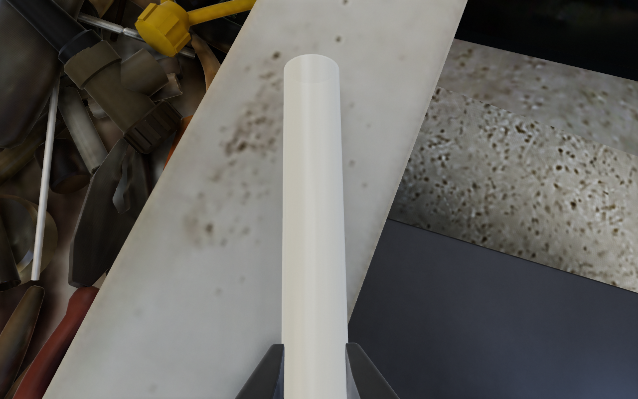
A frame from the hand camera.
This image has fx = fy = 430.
point (220, 200) depth from viewpoint	0.128 meters
point (599, 313) camera depth	0.531 meters
point (566, 0) distance from lens	0.548 meters
point (59, 227) distance to camera	0.274 meters
